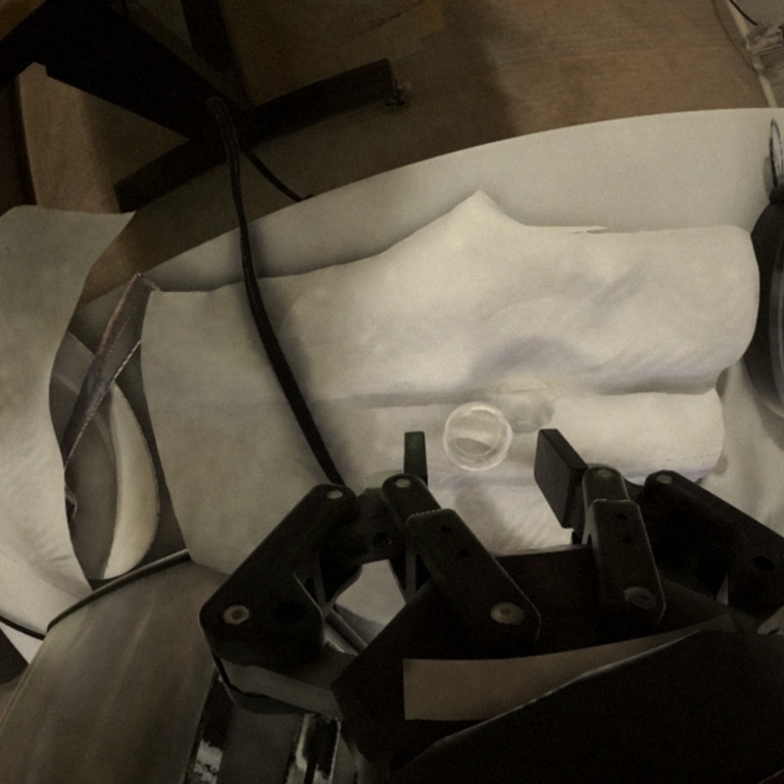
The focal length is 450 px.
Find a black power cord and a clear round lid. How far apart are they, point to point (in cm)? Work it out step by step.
Black power cord: at (281, 365), depth ≈ 19.3 cm
Clear round lid: at (478, 420), depth ≈ 19.8 cm
Difference across the image ≈ 9.0 cm
Depth difference = 19.8 − 19.3 = 0.5 cm
Total distance = √(difference across the image² + depth difference²) = √(9.0² + 0.5²) = 9.0 cm
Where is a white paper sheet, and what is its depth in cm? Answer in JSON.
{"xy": [32, 285], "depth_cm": 18.0}
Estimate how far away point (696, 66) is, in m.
0.775
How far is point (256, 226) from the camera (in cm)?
19.1
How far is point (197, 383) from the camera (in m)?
0.190
